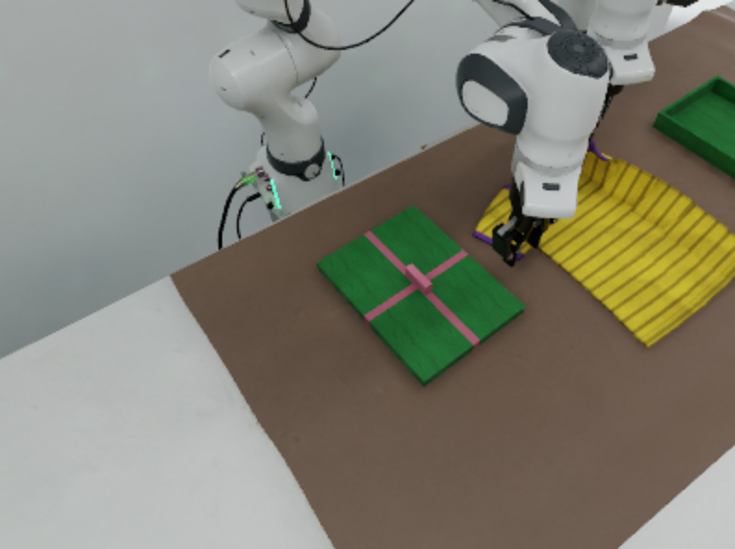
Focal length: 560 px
How far from pixel (434, 538) is pixel (593, 359)?
[a] 27.1 centimeters [b] 56.0 centimeters [c] 38.9 centimeters [d] 18.8 centimeters
c
Which is closer: the lid @ (393, 261), pixel (434, 538)?
[a] pixel (434, 538) [b] the lid @ (393, 261)
a
How far back from the lens is pixel (452, 396)?
[a] 179.7 centimeters [b] 88.0 centimeters
b
